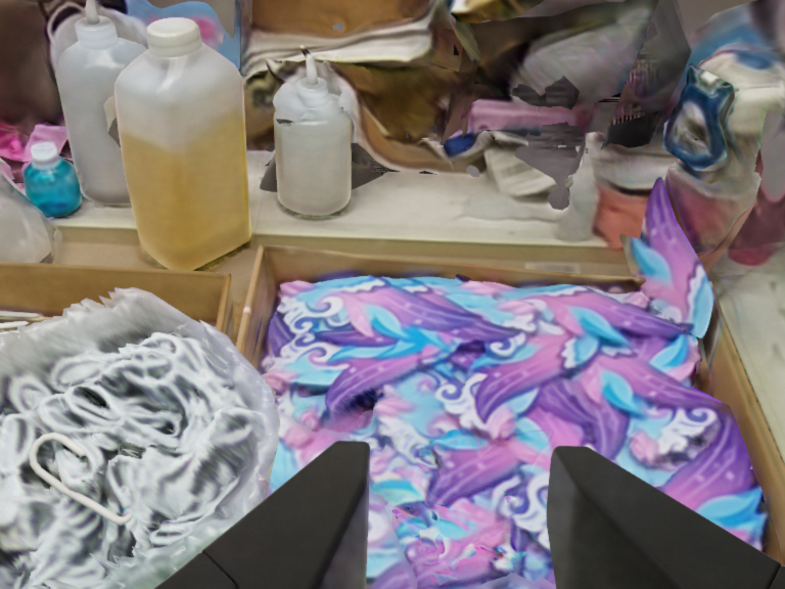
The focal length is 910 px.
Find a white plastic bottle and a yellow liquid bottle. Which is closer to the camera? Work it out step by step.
White plastic bottle: pixel (316, 190), depth ~ 86.5 cm
Yellow liquid bottle: pixel (200, 119), depth ~ 72.4 cm
Comparison: 72.4 < 86.5
Answer: yellow liquid bottle
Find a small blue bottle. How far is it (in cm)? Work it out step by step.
Pixel: (61, 183)
Edge pixels: (25, 191), (79, 183)
Size in pixels = sqrt((79 - 25)**2 + (191 - 183)**2) = 55 px
Actual size ~ 4.9 cm
Depth = focal length * actual size / size in pixels = 910 * 4.9 / 55 = 81.1 cm
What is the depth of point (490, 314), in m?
0.731
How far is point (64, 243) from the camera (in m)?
0.838
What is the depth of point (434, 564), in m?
0.571
